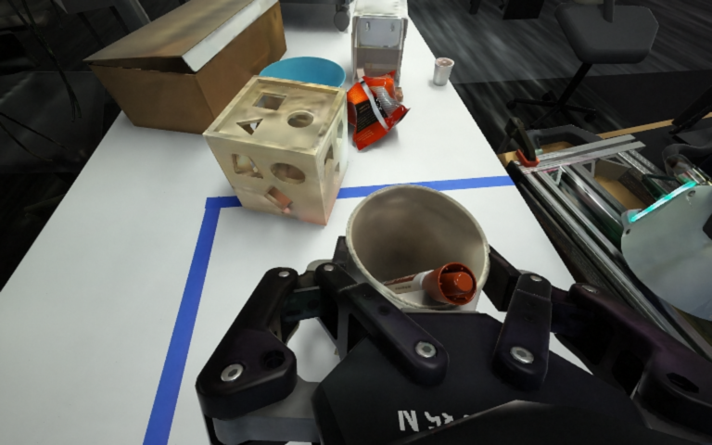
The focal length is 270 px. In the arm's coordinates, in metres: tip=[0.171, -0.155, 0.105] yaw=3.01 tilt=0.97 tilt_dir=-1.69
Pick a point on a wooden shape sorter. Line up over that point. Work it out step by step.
Wooden shape sorter: pixel (269, 129)
Where the gripper would land: (396, 283)
Error right in the image: about -0.150 m
Error up in the image: about 0.189 m
Image right, in the arm's axes = (cos(yaw), sin(yaw)) = (cos(3.01), sin(3.01)) = (-0.991, 0.131)
Image up, in the arm's axes = (-sin(yaw), cos(yaw)) = (-0.131, -0.991)
Move = error right * image right + error up * image up = -0.150 * (-0.991, 0.131) + 0.189 * (-0.131, -0.991) = (0.124, -0.207) m
Target = tip + move = (0.171, -0.155) + (0.124, -0.207) = (0.295, -0.362) m
Distance to move = sqrt(0.124^2 + (-0.207)^2) = 0.241 m
Lined up before the move (within 0.02 m)? 0.241 >= 0.02, so no
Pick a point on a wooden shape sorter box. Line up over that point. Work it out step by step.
Wooden shape sorter box: pixel (286, 171)
Where the gripper would land: (396, 283)
Error right in the image: about -0.169 m
Error up in the image: about 0.251 m
Image right, in the arm's axes = (cos(yaw), sin(yaw)) = (cos(3.01), sin(3.01)) = (-0.991, 0.131)
Image up, in the arm's axes = (-sin(yaw), cos(yaw)) = (-0.131, -0.991)
Move = error right * image right + error up * image up = -0.169 * (-0.991, 0.131) + 0.251 * (-0.131, -0.991) = (0.135, -0.271) m
Target = tip + move = (0.171, -0.155) + (0.135, -0.271) = (0.306, -0.426) m
Distance to move = sqrt(0.135^2 + (-0.271)^2) = 0.303 m
Lined up before the move (within 0.02 m)? 0.303 >= 0.02, so no
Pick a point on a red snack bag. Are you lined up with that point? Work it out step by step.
Red snack bag: pixel (378, 94)
Where the gripper would land: (396, 283)
Error right in the image: about -0.012 m
Error up in the image: about 0.394 m
Image right, in the arm's axes = (cos(yaw), sin(yaw)) = (cos(3.01), sin(3.01)) = (-0.991, 0.131)
Image up, in the arm's axes = (-sin(yaw), cos(yaw)) = (-0.131, -0.991)
Move = error right * image right + error up * image up = -0.012 * (-0.991, 0.131) + 0.394 * (-0.131, -0.991) = (-0.040, -0.392) m
Target = tip + move = (0.171, -0.155) + (-0.040, -0.392) = (0.131, -0.547) m
Distance to move = sqrt((-0.040)^2 + (-0.392)^2) = 0.394 m
Lined up (within 0.02 m)? 0.394 >= 0.02, so no
